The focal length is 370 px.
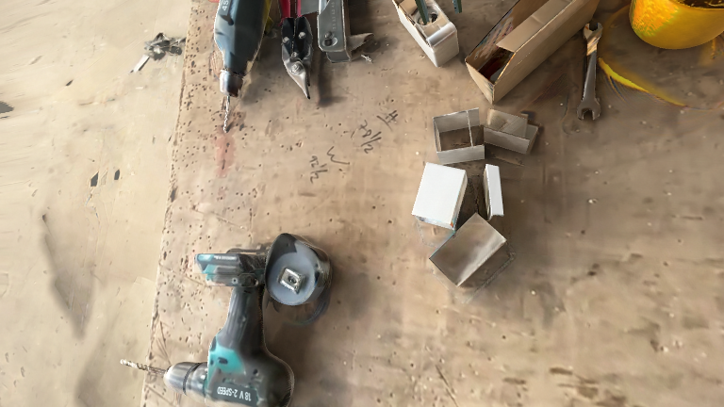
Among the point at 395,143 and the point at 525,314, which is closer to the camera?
the point at 525,314

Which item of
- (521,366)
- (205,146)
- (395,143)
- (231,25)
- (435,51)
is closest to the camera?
(521,366)

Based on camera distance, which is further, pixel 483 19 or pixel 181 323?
pixel 181 323

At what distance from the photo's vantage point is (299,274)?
46.2cm

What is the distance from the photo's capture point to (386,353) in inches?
17.61

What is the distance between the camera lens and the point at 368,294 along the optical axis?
0.468m

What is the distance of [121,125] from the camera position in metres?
1.894

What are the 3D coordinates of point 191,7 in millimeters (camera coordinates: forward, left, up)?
(660, 303, 350)

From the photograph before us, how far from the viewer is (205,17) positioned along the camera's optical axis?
645 millimetres

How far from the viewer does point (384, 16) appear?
1.747 ft

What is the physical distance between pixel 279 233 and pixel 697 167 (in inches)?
19.24

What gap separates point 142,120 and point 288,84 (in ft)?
5.362

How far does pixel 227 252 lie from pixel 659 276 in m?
0.527

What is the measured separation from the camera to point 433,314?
0.438 metres

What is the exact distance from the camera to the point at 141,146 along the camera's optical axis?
1819 millimetres

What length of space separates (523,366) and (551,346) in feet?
0.117

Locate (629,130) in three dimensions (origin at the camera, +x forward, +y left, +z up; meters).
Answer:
(0.407, -0.293, 0.080)
